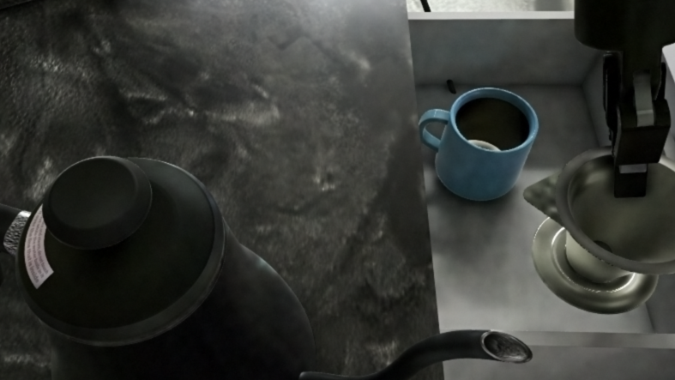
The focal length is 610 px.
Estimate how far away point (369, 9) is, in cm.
53.8
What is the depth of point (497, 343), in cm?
23.2
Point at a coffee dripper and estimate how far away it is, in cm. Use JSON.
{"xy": [584, 219], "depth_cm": 48.1}
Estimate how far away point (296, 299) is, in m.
0.352
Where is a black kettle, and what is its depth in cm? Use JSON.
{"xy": [236, 373], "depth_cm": 27.2}
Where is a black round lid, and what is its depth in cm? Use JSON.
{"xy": [99, 284], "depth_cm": 21.8}
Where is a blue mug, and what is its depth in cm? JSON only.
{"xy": [463, 162], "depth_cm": 57.9}
